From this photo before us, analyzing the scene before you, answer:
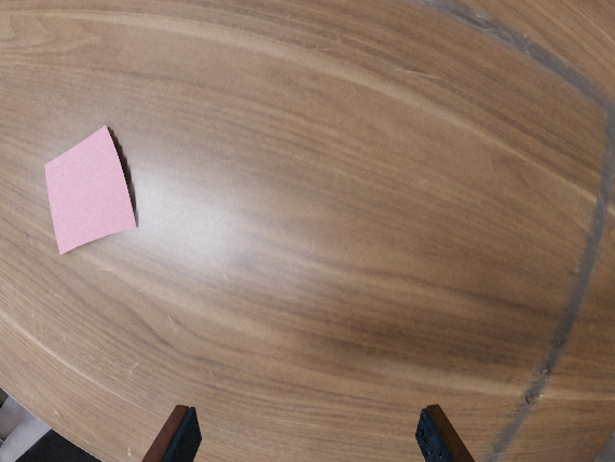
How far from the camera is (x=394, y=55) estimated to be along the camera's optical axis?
184mm

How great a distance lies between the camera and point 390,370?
0.205m

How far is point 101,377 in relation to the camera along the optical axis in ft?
0.683

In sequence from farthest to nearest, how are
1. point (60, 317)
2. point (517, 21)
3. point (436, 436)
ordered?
point (60, 317) → point (517, 21) → point (436, 436)

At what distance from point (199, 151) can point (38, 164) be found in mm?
147

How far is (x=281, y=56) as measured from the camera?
18.4cm

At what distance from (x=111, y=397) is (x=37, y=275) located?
0.118 meters

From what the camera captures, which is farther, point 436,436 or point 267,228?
point 267,228

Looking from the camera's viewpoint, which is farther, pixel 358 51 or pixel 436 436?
pixel 358 51

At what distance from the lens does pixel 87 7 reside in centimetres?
17.7

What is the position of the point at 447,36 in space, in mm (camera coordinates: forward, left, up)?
(181, -98, 134)

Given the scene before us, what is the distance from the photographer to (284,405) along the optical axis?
0.683 ft

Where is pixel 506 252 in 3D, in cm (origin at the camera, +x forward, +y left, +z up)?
(19.7, -13.9, -1.7)

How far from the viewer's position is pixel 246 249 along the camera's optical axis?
19.7 centimetres

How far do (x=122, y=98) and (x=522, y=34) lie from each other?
0.307 m

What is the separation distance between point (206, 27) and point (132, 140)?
93mm

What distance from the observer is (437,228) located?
0.195 metres
